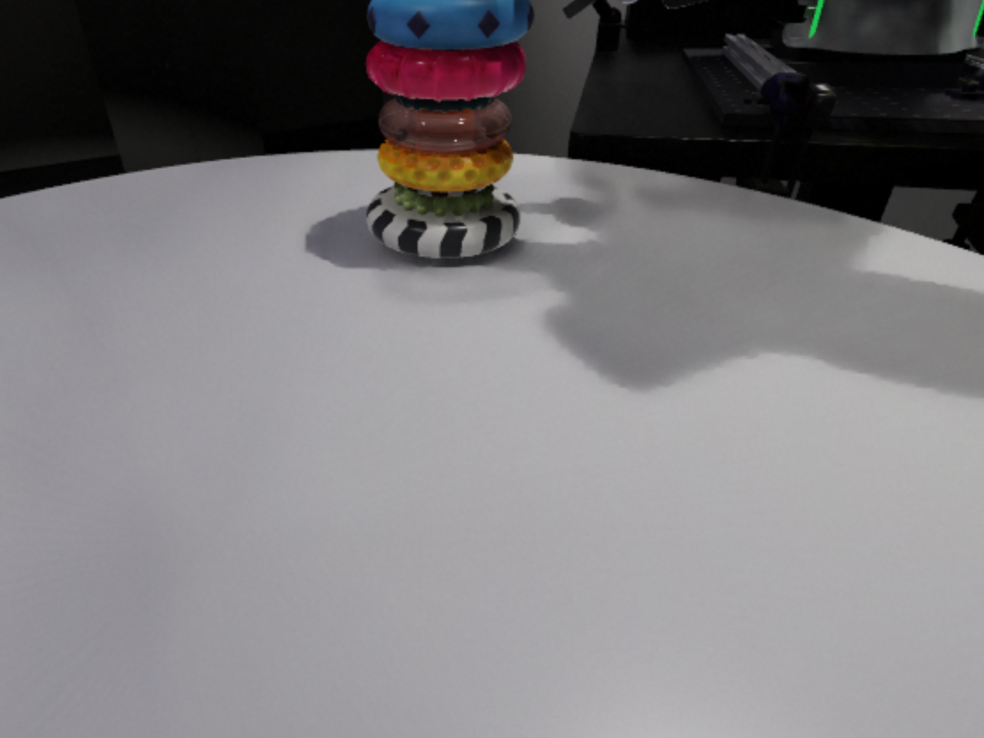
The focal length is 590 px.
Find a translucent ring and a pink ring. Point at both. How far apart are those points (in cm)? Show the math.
Translucent ring: pixel (448, 135), depth ~ 34.0 cm
Pink ring: pixel (397, 62), depth ~ 32.6 cm
Gap across the image ~ 4.7 cm
Depth gap = 34.0 - 32.6 = 1.4 cm
Straight-line distance = sqrt(gap across the image**2 + depth gap**2) = sqrt(4.7**2 + 1.4**2) = 4.9 cm
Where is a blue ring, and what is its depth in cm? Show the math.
Location: (415, 15)
Edge pixels: (368, 17), (534, 17)
Size in the image = 534 - 368 = 166 px
Real size ~ 9.2 cm
Depth = focal length * real size / size in the image = 590 * 9.2 / 166 = 32.7 cm
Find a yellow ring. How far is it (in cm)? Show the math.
Location: (476, 169)
Edge pixels: (379, 165), (511, 165)
Size in the image = 511 - 379 = 132 px
Real size ~ 8.3 cm
Depth = focal length * real size / size in the image = 590 * 8.3 / 132 = 37.1 cm
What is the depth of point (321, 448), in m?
0.240
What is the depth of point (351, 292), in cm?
34.7
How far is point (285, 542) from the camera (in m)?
0.202
